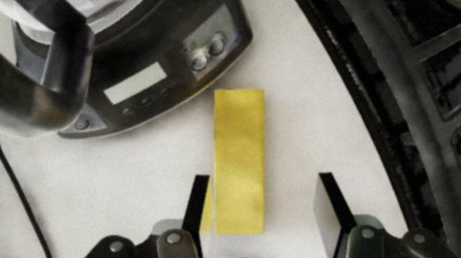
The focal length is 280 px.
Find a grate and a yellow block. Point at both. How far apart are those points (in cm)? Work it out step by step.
Grate: pixel (391, 62), depth ~ 15.1 cm
Yellow block: pixel (238, 124), depth ~ 15.5 cm
Difference across the image ~ 10.1 cm
Depth difference = 15.5 - 15.1 = 0.4 cm
Total distance = sqrt(difference across the image**2 + depth difference**2) = sqrt(10.1**2 + 0.4**2) = 10.1 cm
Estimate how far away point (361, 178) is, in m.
0.18
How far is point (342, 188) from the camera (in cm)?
18.0
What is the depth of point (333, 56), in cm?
20.1
